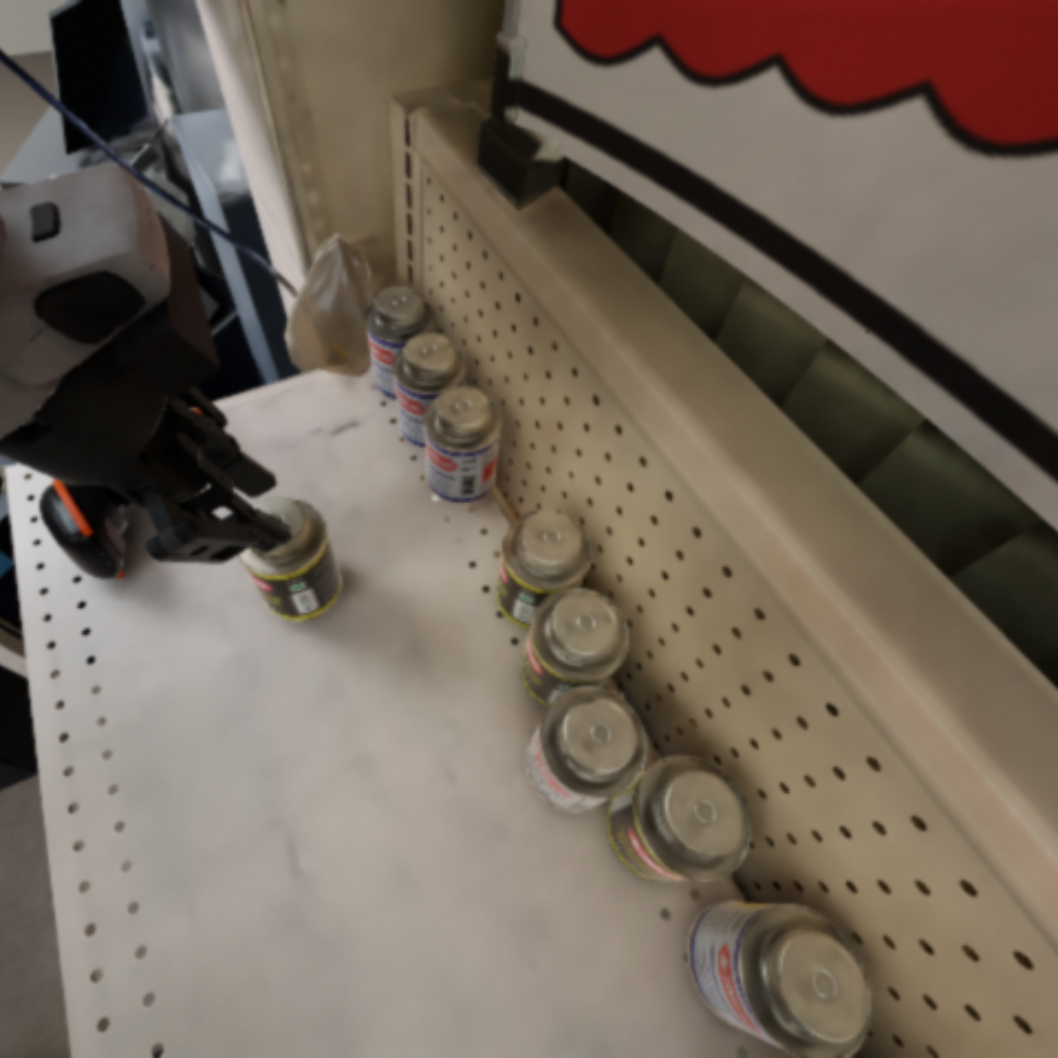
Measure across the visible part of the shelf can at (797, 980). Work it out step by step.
Actual size ≈ 10.6 cm
Edges: (690, 928), (871, 1016)
Apparent size = √((871 − 690)² + (1016 − 928)²) = 201 px
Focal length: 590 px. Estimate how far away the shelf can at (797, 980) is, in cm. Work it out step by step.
Depth = focal length × actual size ÷ apparent size = 590 × 10.6 ÷ 201 = 31.1 cm
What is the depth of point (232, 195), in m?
0.703
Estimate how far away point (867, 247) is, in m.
0.259
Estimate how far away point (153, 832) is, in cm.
39.5
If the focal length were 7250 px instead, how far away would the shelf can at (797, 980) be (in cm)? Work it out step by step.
Depth = focal length × actual size ÷ apparent size = 7250 × 10.6 ÷ 201 = 382.3 cm
